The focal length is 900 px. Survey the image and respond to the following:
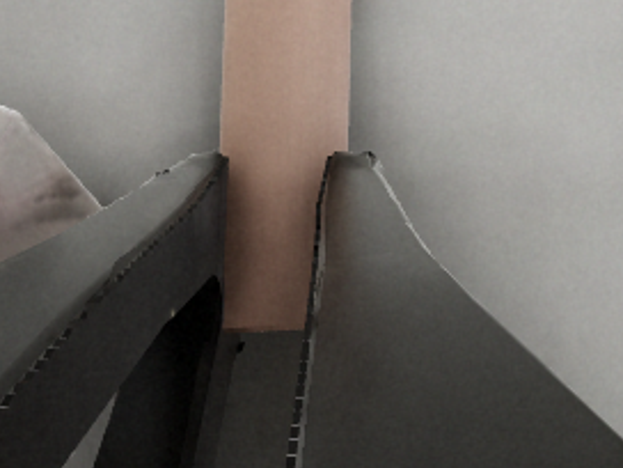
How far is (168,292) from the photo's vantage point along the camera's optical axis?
0.073 meters

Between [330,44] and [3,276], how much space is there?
0.159ft

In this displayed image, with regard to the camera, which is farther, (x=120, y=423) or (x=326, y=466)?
(x=120, y=423)

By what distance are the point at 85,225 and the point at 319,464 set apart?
1.54 inches

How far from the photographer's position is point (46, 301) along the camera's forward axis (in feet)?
0.186

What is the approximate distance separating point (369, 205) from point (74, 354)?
0.030 metres

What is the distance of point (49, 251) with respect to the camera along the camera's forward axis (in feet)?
0.217

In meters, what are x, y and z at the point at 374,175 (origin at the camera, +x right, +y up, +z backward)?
(0.006, 0.006, -0.086)

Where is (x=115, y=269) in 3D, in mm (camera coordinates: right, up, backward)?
(-13, -2, -63)

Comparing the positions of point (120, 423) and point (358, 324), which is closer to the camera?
point (358, 324)

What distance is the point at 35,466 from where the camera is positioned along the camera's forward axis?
0.164ft

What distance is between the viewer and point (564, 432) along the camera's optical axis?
4.1 cm

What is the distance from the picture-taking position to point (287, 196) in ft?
0.298

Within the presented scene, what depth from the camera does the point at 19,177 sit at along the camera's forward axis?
0.084 m

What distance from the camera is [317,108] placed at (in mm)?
94
